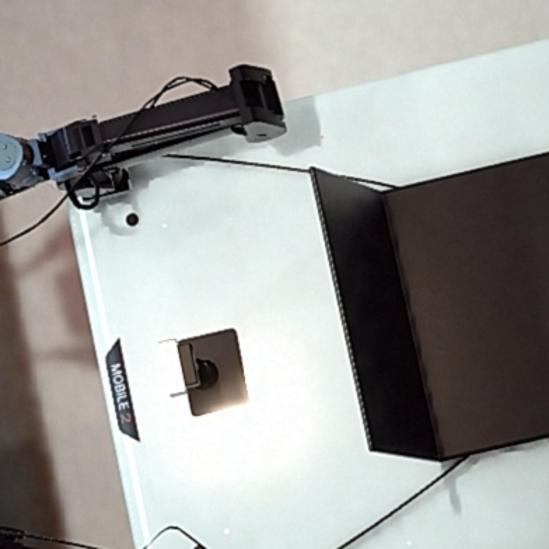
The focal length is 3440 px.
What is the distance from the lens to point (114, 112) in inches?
217.90

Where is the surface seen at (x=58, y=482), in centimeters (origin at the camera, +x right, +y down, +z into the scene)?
(-34.2, 32.9, 545.4)

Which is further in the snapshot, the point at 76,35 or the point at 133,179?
the point at 76,35

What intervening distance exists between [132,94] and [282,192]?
87.6 centimetres

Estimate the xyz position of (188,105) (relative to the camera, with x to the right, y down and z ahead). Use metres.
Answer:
(-0.113, -0.222, 4.528)

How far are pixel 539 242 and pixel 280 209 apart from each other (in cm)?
36.1

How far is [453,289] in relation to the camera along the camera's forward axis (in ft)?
15.193

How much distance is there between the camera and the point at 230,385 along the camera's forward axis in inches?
183.95

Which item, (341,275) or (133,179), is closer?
(341,275)

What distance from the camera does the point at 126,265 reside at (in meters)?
4.727

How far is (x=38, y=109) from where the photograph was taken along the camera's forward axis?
555.4 cm

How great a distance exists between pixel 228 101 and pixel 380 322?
352 millimetres

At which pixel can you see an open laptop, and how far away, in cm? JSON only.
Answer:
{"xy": [433, 331], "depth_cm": 462.5}

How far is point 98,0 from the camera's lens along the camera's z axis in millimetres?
5568

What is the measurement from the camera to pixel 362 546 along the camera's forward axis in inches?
181.58

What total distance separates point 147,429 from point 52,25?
1095 mm

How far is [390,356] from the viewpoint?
451.9 centimetres
